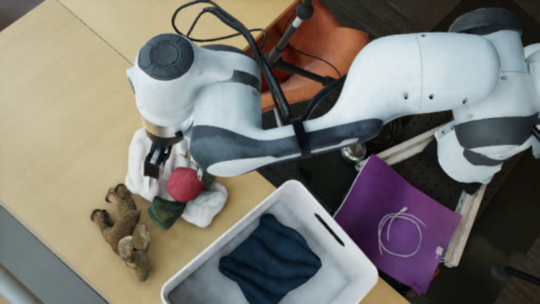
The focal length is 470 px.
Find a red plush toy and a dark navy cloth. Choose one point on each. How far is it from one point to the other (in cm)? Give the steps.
Red plush toy: at (188, 184), depth ~ 103.7 cm
Dark navy cloth: at (275, 266), depth ~ 107.8 cm
Gap across the image ~ 27.3 cm
Depth gap = 107.8 - 103.7 = 4.1 cm
Total distance = sqrt(gap across the image**2 + depth gap**2) = sqrt(27.3**2 + 4.1**2) = 27.6 cm
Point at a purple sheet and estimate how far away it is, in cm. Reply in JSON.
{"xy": [362, 209], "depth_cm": 115.0}
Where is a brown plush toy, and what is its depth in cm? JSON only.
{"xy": [131, 216], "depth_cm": 102.2}
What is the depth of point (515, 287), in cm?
204.7
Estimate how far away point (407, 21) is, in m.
2.432
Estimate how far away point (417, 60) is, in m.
0.594
